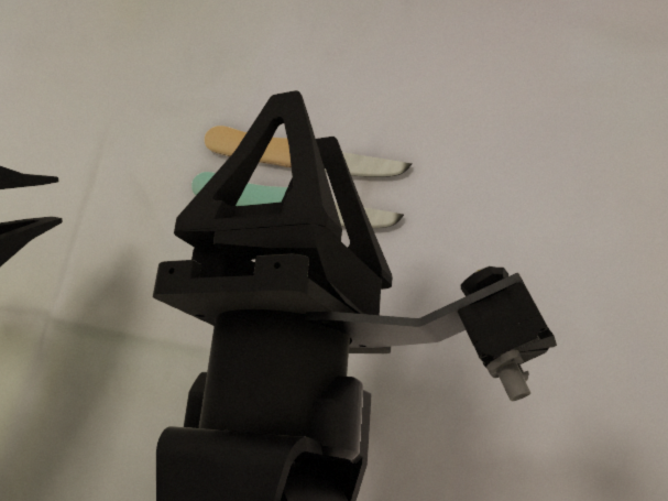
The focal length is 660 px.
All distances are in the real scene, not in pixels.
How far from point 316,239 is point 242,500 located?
0.091 meters

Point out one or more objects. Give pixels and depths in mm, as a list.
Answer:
- tan folding knife (357,169): 447 mm

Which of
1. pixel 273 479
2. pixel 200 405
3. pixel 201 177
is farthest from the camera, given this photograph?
pixel 201 177

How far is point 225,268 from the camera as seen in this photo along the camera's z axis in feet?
0.868

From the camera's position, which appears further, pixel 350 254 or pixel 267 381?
pixel 350 254

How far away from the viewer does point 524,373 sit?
0.233 meters

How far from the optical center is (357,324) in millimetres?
246

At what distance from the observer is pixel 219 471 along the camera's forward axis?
8.85 inches

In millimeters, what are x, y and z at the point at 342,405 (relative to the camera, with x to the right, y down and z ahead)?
(3, 57, 245)

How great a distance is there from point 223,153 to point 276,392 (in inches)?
11.50

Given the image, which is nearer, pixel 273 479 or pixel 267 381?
pixel 273 479

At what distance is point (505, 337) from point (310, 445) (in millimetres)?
76

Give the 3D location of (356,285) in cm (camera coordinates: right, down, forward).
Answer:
(0.9, 1.4, 27.1)

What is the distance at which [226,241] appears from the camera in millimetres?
250

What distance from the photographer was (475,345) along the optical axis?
9.12 inches

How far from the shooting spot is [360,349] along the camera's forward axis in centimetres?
30.6

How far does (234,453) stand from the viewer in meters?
0.226

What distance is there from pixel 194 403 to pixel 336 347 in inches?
2.44
